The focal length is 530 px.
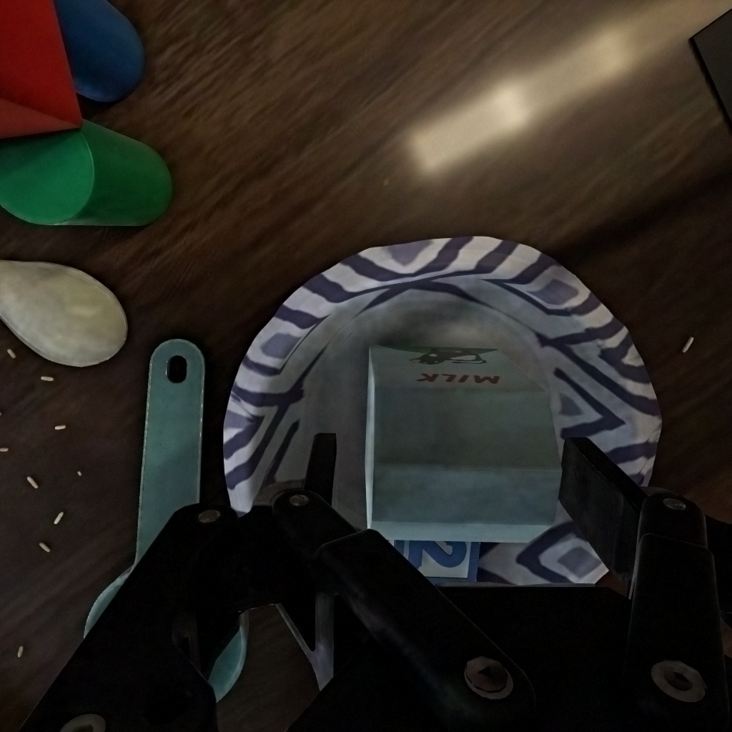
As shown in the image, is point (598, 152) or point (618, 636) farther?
point (598, 152)

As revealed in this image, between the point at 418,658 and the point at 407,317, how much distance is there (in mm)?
144

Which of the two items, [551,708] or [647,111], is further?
[647,111]

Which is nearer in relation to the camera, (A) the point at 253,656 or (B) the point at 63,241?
(B) the point at 63,241

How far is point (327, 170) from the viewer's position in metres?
0.19

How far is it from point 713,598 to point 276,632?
204 millimetres

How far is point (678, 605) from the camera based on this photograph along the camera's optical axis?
0.265 ft

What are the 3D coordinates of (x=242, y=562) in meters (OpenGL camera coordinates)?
(-0.026, -0.041, -0.110)

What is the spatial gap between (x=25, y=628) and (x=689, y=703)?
27.1cm

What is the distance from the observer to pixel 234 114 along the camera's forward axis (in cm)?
18.4

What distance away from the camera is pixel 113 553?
229mm

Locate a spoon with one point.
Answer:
(58,300)

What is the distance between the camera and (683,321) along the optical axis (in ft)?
0.68

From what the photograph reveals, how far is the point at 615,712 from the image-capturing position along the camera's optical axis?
0.07m

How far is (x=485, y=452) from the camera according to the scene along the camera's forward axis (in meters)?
0.14

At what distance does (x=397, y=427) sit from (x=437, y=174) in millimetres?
99

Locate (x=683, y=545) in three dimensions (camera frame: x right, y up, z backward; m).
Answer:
(0.057, -0.032, -0.095)

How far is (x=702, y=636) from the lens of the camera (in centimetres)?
7.5
